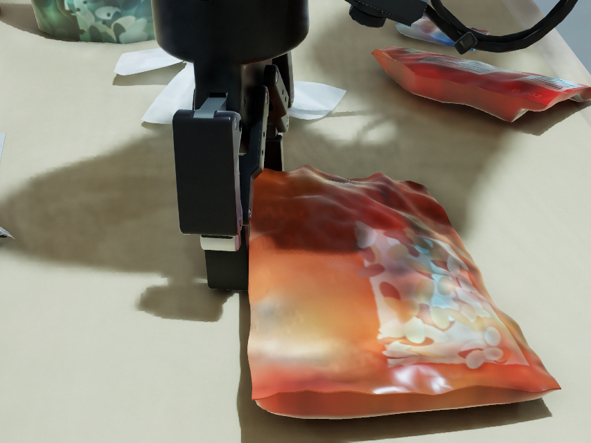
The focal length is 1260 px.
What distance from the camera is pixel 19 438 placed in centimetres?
53.4

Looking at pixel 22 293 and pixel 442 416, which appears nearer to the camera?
pixel 442 416

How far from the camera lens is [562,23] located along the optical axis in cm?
246.7

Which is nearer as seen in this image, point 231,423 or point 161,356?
point 231,423

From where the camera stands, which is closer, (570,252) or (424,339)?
(424,339)

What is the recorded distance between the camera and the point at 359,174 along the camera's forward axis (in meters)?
0.73

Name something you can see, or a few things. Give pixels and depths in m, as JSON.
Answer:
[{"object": "red packet", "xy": [481, 94], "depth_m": 0.780}, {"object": "orange snack bag", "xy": [385, 333], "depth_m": 0.545}]

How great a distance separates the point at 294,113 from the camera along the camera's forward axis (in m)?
0.79

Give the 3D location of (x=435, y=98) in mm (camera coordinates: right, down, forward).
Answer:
(90, -79, 812)

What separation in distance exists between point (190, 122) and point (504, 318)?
166mm

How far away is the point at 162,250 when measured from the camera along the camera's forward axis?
66.4cm

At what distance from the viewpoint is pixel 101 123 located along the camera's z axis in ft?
2.64

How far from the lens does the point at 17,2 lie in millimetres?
1008

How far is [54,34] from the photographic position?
0.94m

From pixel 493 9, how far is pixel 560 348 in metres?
0.44

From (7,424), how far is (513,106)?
37.7 centimetres

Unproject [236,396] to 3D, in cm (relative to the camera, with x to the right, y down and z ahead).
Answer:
(-2.6, 7.7, 55.4)

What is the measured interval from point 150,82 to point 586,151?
29.9 centimetres
